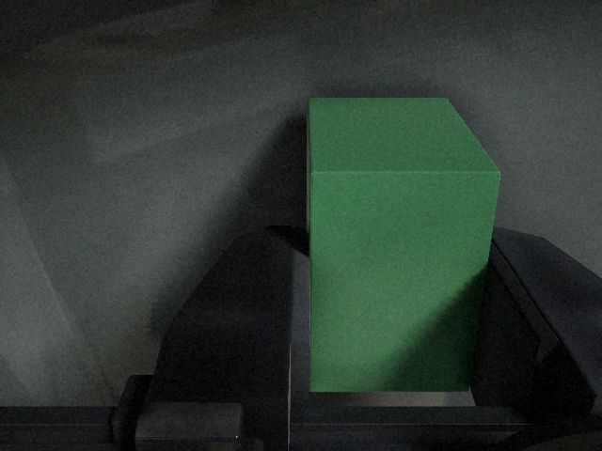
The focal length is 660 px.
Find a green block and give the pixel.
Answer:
(375, 296)

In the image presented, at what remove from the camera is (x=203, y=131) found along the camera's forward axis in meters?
0.13

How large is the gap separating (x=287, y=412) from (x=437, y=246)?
39mm

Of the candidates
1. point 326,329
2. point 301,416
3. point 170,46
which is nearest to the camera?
point 301,416

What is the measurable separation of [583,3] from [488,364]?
0.07 m

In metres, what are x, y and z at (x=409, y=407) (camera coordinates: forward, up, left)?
(0.077, -0.021, -0.013)

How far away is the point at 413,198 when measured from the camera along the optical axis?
91 millimetres

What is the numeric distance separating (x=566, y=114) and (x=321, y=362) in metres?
0.07

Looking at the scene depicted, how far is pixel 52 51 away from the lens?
12.4 centimetres

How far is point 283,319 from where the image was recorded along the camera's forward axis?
7.9cm

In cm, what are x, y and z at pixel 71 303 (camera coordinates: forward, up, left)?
(14.7, -1.7, 5.1)

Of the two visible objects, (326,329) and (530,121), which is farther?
(530,121)

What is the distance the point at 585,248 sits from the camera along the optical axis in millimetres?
144

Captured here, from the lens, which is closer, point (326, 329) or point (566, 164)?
point (326, 329)

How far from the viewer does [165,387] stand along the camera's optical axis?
0.219ft

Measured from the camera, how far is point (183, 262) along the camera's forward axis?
0.14 meters

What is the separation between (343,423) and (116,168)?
81mm

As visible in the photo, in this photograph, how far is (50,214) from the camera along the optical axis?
0.14 meters
